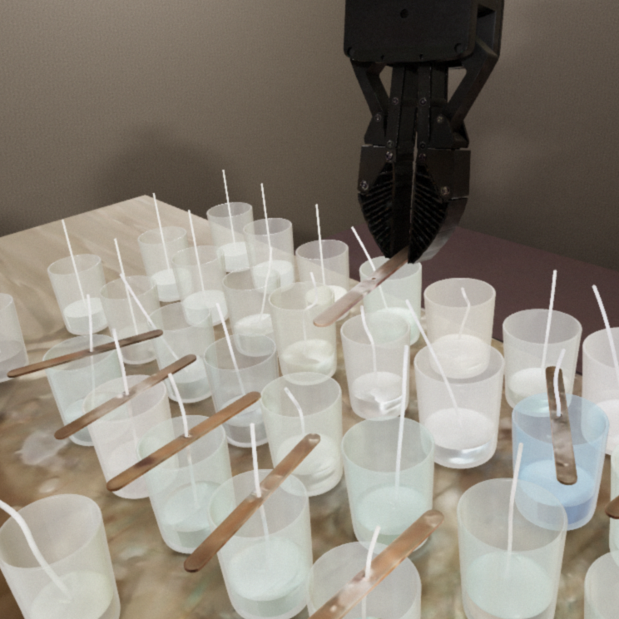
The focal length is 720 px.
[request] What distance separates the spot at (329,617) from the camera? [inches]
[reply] About 12.8 inches.
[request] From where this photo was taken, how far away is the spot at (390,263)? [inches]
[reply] About 17.7 inches.
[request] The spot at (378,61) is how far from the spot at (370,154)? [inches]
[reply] About 2.2 inches.
